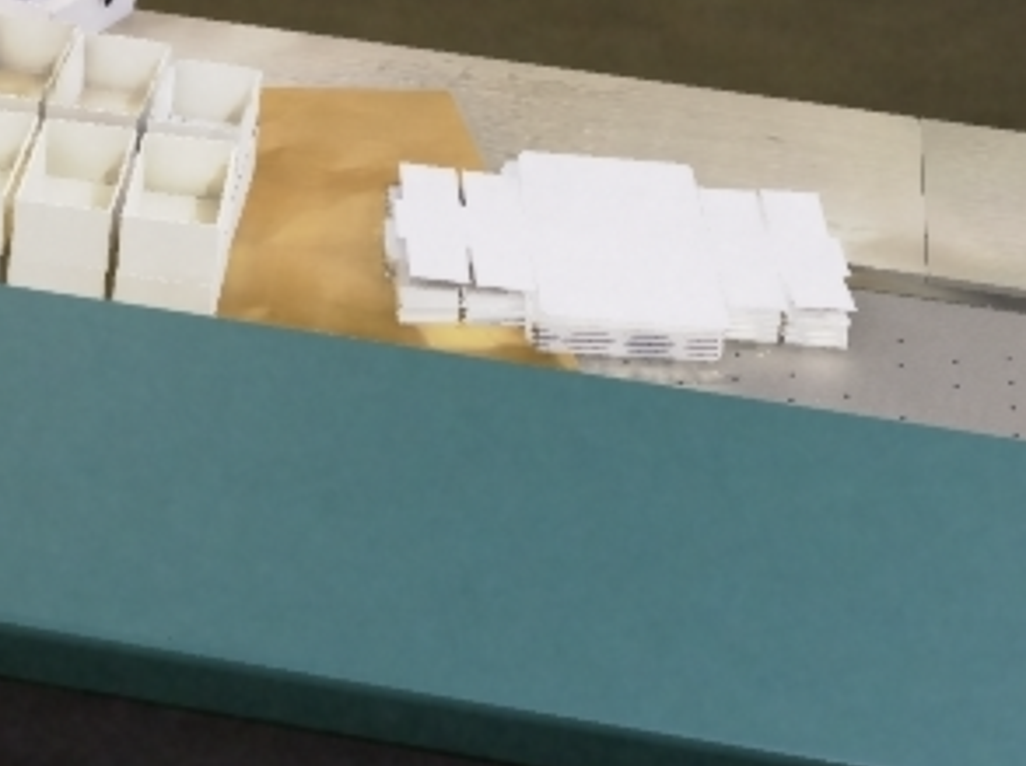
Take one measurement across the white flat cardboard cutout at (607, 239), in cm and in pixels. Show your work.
Physical size ~ 37.4 cm
Opposite edges: (395, 221), (843, 259)
Size in the image = sqrt((843 - 395)**2 + (259 - 221)**2) = 450 px
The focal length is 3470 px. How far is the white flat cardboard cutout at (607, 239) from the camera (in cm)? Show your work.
Distance from the camera = focal length * physical size / size in the image = 3470 * 37.4 / 450 = 288.4 cm
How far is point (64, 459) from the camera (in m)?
2.101
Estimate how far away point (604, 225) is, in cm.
292.5
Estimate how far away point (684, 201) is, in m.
2.973
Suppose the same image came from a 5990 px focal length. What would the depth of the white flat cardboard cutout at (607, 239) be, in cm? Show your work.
Distance from the camera = focal length * physical size / size in the image = 5990 * 37.4 / 450 = 497.8 cm
